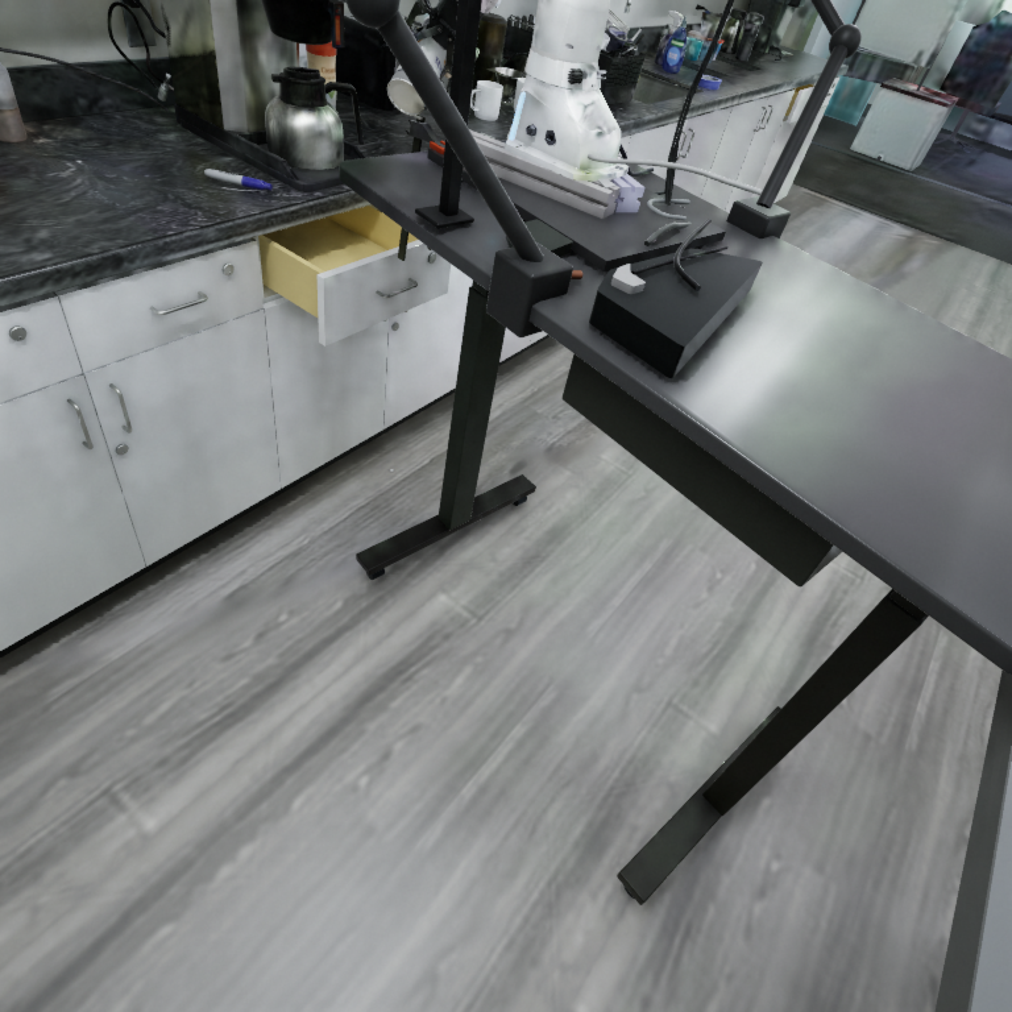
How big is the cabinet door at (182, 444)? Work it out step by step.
Physical span ≈ 39.7 cm
Opposite edges: (113, 467), (273, 414)
Span in the image = √((273 - 113)² + (467 - 414)²) = 169 px
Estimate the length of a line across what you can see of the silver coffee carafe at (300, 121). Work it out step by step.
Physical span ≈ 20.9 cm
Opposite edges: (264, 118), (362, 127)
Span in the image = √((362 - 264)² + (127 - 118)²) = 98 px
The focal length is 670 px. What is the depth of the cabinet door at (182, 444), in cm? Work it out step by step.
Distance = focal length × physical span / span in the image = 670 × 39.7 / 169 = 157.4 cm
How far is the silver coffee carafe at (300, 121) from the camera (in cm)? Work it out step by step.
Distance = focal length × physical span / span in the image = 670 × 20.9 / 98 = 142.9 cm
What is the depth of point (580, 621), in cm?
185.0
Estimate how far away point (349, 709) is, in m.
1.556
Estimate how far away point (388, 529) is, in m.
1.969
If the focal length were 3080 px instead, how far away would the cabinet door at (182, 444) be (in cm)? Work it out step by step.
Distance = focal length × physical span / span in the image = 3080 × 39.7 / 169 = 723.5 cm
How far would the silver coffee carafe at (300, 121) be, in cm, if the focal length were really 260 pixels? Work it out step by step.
Distance = focal length × physical span / span in the image = 260 × 20.9 / 98 = 55.4 cm
